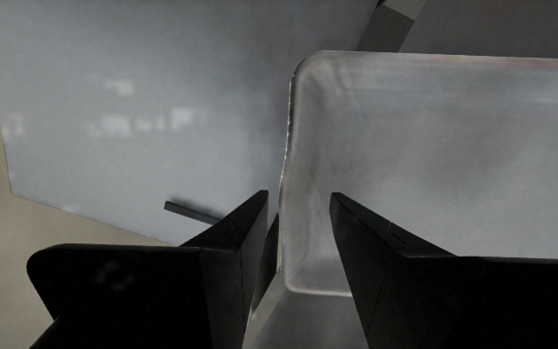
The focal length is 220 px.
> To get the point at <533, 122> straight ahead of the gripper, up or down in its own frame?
up
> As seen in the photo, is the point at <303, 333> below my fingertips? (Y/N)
Y.
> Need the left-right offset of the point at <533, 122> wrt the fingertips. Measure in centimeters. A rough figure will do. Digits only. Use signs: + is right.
11
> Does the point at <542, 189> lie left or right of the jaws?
right
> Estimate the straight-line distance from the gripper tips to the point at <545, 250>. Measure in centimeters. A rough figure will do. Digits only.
15
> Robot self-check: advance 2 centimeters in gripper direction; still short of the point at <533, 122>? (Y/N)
N.
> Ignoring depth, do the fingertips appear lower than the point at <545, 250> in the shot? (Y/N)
N.
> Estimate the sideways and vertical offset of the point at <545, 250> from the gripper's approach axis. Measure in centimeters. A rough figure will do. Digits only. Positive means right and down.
(15, 4)
